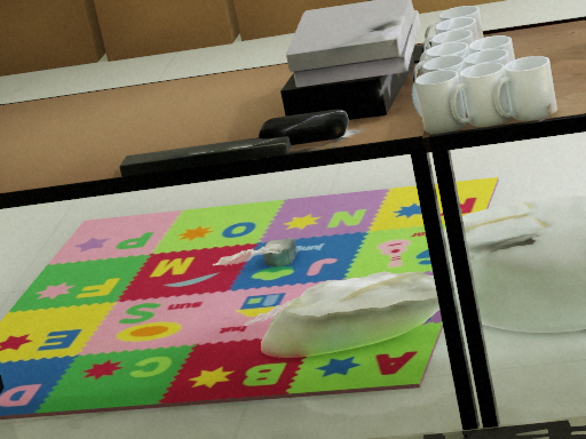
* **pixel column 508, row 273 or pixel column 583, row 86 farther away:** Pixel column 508, row 273.
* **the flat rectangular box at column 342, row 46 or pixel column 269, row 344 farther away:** Pixel column 269, row 344.
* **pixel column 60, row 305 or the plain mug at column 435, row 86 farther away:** Pixel column 60, row 305.
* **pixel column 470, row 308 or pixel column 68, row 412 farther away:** Pixel column 68, row 412.
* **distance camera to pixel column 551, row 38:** 427 cm.
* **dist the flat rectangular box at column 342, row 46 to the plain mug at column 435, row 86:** 24 cm.
